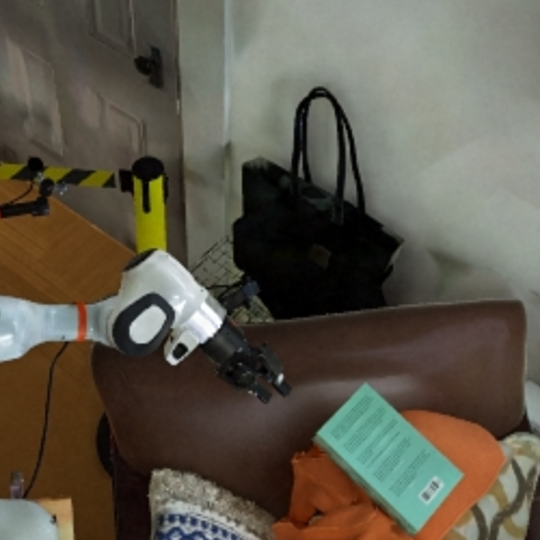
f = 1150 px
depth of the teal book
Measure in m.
2.07
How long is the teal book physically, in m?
0.24
